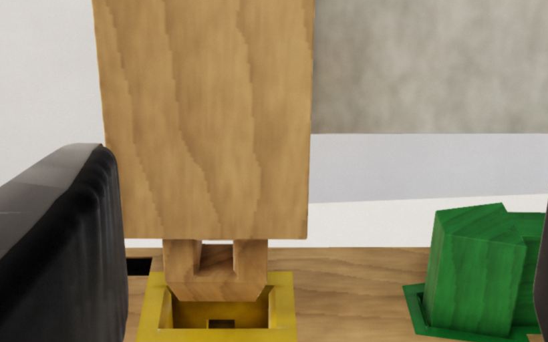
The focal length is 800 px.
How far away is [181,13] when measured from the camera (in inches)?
4.24

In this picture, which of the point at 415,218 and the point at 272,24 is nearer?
the point at 272,24

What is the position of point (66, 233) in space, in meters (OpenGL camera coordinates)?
(-0.016, -0.005, -0.063)

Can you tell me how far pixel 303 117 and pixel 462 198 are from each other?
35.6 cm

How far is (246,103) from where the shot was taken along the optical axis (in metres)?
0.114

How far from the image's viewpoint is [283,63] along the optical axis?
0.111 metres

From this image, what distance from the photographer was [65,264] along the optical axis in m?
0.062

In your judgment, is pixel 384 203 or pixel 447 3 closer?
pixel 447 3

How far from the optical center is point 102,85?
0.112 m

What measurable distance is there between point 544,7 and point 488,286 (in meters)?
0.051

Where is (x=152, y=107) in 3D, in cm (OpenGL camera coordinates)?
(-1.7, 0.9, -11.4)

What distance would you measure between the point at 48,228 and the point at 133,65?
0.174ft

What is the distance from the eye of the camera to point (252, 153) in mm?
118

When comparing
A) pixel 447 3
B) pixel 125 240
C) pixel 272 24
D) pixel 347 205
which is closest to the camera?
pixel 272 24

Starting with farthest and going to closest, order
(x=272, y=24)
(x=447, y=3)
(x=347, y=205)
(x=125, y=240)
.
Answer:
1. (x=347, y=205)
2. (x=125, y=240)
3. (x=447, y=3)
4. (x=272, y=24)

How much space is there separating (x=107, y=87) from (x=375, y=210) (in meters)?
0.340

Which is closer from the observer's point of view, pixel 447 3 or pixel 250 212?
pixel 250 212

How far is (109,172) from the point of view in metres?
0.079

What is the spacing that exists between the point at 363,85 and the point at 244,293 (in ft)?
0.146

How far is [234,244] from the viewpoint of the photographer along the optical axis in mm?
137

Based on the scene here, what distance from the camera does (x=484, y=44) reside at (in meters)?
0.148

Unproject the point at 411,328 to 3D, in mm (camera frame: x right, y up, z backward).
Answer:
(24, -28, -143)
